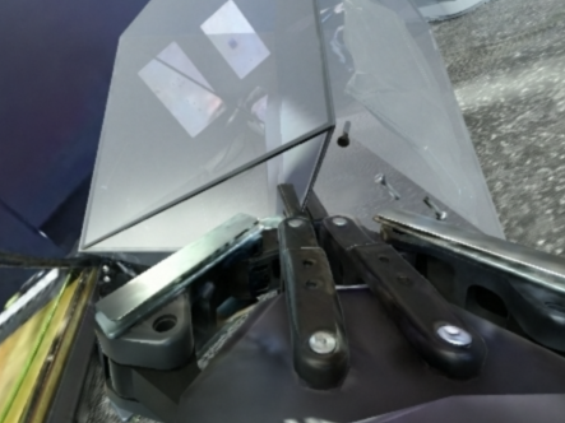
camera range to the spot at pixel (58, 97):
57.8cm
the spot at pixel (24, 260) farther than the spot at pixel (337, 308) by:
26.9cm
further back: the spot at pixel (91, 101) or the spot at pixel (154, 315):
The spot at pixel (91, 101)
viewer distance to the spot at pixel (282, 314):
9.4cm
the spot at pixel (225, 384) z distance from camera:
7.5cm
